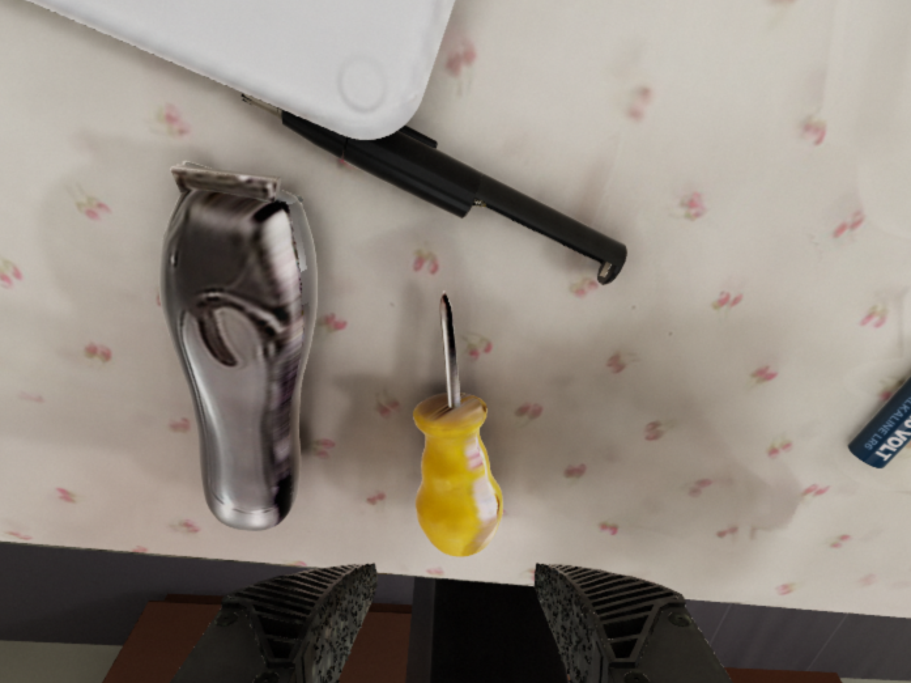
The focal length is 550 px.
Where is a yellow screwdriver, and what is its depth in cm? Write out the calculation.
Pixel: (448, 454)
Edges: (454, 325), (460, 557)
Apparent span = √((460 - 454)² + (557 - 325)²) = 232 px
Physical span ≈ 8.6 cm
Distance from the camera = focal length · physical span / apparent span = 550 · 8.6 / 232 = 20.4 cm
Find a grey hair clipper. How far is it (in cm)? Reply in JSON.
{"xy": [226, 276], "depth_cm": 14.6}
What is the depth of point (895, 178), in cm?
16.3
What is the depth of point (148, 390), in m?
0.205
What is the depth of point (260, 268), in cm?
14.7
